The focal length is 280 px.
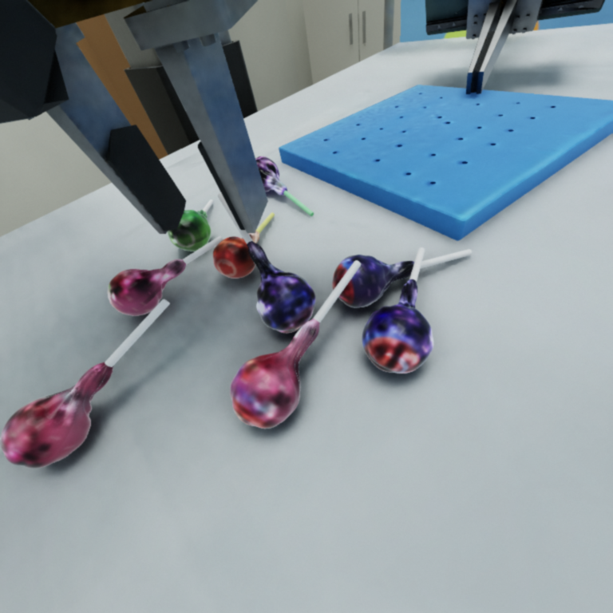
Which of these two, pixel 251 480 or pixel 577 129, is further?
pixel 577 129

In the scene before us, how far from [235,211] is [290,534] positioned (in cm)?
12.4

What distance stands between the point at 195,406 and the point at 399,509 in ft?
0.293

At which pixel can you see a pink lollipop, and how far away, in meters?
[23, 441], 0.101 meters

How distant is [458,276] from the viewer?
146 millimetres

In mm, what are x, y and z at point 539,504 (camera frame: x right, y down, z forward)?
(71, 60, 83)

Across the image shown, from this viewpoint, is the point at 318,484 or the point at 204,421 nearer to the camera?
the point at 318,484

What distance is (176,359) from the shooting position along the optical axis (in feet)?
0.470

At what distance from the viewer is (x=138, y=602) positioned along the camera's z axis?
0.279ft

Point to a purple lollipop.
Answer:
(287, 294)

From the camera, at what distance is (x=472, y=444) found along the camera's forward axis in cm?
9.6

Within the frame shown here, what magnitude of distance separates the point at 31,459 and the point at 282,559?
3.89 inches

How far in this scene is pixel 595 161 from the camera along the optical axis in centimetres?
19.1

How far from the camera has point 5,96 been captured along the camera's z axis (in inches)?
2.30

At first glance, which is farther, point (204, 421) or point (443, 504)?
point (204, 421)

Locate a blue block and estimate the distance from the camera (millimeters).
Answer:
[461,183], 176 millimeters

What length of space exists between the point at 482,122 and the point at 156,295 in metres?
0.282

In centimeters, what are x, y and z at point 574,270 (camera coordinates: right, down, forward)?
(13.1, -1.7, 13.6)

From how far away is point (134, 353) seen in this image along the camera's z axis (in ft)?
0.494

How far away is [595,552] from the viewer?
7.5 centimetres
